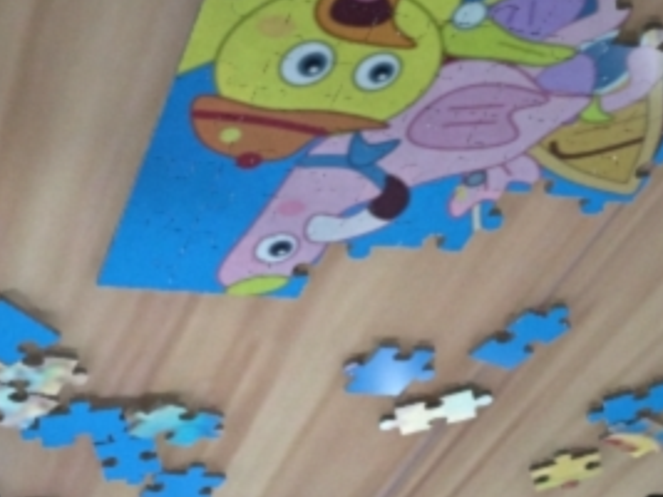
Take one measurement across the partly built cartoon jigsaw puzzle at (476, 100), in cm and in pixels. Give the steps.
True span ~ 7.8 cm
Edges: (216, 120), (627, 90)
Span in the image = sqrt((627 - 216)**2 + (120 - 90)**2) = 412 px
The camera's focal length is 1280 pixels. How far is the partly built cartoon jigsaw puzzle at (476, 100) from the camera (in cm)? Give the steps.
Depth = focal length * true span / span in the image = 1280 * 7.8 / 412 = 24.2 cm
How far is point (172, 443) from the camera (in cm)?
32.6
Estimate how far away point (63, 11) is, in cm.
20.8
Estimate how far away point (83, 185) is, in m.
0.244
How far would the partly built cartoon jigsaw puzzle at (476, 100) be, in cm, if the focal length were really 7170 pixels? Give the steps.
Depth = focal length * true span / span in the image = 7170 * 7.8 / 412 = 135.7 cm
